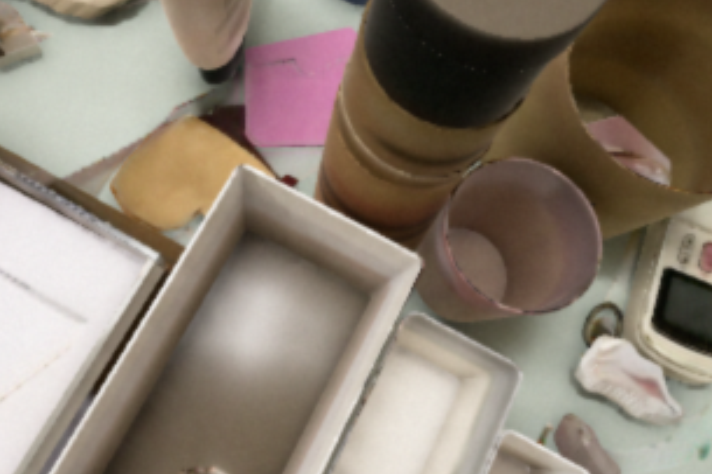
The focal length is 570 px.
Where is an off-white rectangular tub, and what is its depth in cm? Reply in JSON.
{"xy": [171, 428], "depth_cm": 31.2}
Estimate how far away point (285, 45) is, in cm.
36.9
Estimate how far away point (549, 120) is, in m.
0.277
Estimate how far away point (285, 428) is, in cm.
31.6
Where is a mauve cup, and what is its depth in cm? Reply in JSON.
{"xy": [545, 262], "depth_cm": 30.6}
